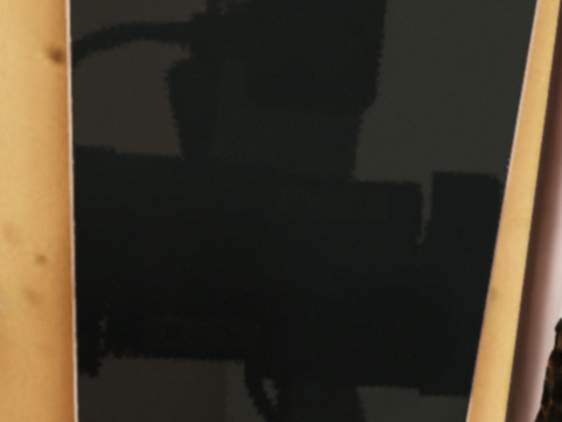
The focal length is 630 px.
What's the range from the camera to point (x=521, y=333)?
In this image, the depth of point (x=521, y=333) is roughly 12.3 centimeters.

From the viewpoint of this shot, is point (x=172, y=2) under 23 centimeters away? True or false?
True

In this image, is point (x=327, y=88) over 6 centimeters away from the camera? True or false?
True

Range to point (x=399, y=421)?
The range from the camera to point (x=399, y=421) is 11.6 centimeters.

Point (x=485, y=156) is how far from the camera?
The image puts point (x=485, y=156) at a depth of 10.3 centimeters.

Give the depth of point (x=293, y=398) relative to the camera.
Relative to the camera, point (x=293, y=398) sits at a depth of 11.5 centimeters.

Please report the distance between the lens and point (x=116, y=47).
Relative to the camera, point (x=116, y=47) sits at a depth of 9.9 centimeters.

